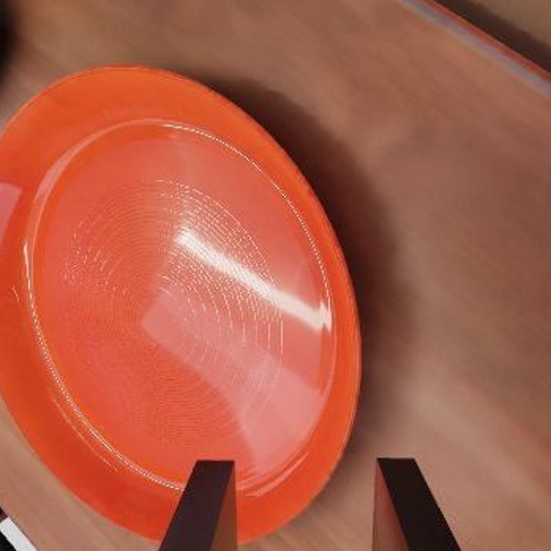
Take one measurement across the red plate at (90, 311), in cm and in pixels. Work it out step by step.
Real size ~ 18.3 cm
Opposite edges: (52, 83), (276, 530)
Apparent size = sqrt((276 - 52)**2 + (530 - 83)**2) = 500 px
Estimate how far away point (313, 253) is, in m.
0.144
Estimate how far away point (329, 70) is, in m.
0.132
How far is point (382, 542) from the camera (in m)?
0.072
